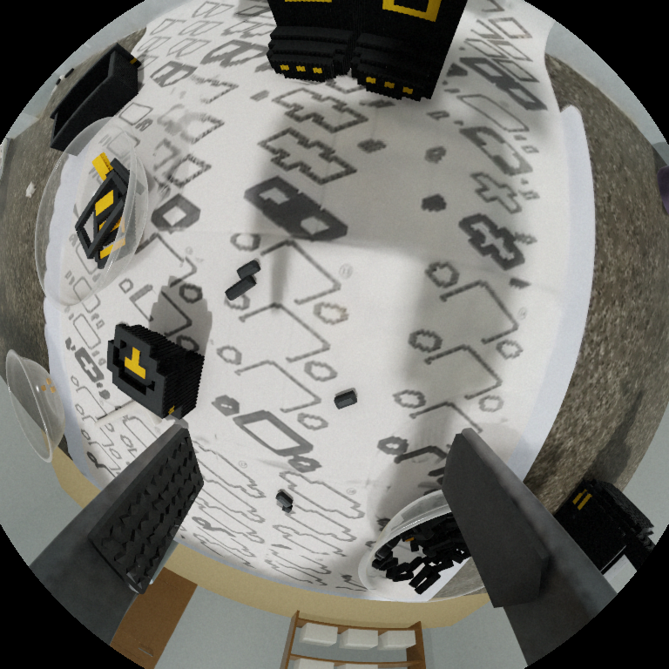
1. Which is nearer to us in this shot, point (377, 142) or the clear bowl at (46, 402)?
point (377, 142)
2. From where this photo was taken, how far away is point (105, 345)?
18 centimetres
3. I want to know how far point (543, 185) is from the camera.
13 centimetres
